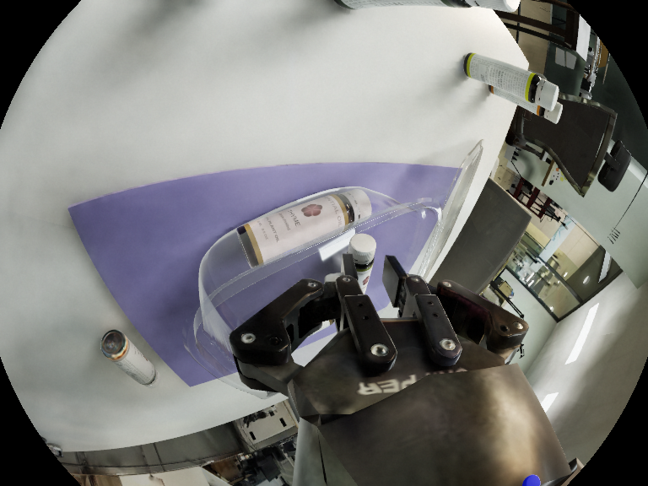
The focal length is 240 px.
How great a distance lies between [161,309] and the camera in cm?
13.0

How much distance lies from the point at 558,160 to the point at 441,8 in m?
1.37

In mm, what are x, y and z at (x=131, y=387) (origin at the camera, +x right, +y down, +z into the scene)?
(-216, 162, 166)

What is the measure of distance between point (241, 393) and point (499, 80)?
517 mm

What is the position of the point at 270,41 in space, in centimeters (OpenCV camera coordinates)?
(-2.3, -8.6, 7.3)

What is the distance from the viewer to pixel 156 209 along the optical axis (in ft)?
0.30

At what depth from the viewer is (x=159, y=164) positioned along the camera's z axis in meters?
0.08

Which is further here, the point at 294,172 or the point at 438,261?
the point at 438,261

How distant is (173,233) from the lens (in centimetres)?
10.6

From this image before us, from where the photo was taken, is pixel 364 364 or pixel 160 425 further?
pixel 160 425

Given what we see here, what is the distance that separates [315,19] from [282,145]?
2.64 inches

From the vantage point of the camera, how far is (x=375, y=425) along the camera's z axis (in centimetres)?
3.6

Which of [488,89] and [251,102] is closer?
[251,102]

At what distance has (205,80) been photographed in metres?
0.07

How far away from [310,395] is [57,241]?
139 millimetres

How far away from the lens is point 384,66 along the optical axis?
106 millimetres

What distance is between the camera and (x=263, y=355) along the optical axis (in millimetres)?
75

